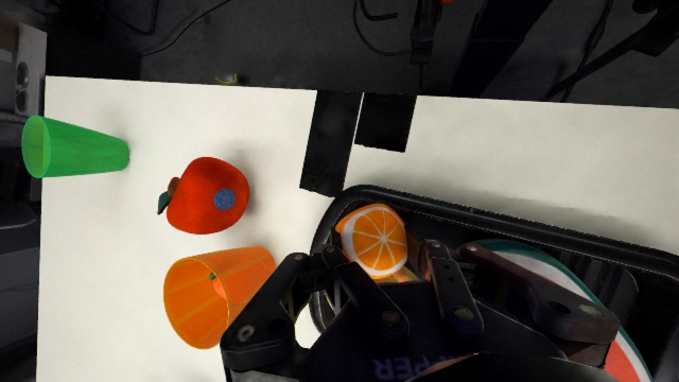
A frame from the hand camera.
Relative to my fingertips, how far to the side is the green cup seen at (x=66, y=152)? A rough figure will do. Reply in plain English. Taken left-right from the claw, the green cup seen at (x=66, y=152) is located 0.36 meters to the left.
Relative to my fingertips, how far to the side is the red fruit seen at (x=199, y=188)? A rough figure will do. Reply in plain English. Taken left-right from the claw, the red fruit seen at (x=199, y=188) is located 0.15 meters to the left.
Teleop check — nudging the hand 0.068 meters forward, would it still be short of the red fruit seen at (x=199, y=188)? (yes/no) no
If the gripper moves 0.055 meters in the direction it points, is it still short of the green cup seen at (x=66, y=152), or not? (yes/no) yes
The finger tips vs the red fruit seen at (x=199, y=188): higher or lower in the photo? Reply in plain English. The finger tips are lower in the photo.
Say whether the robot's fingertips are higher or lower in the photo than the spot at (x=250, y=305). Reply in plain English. The robot's fingertips are higher in the photo.
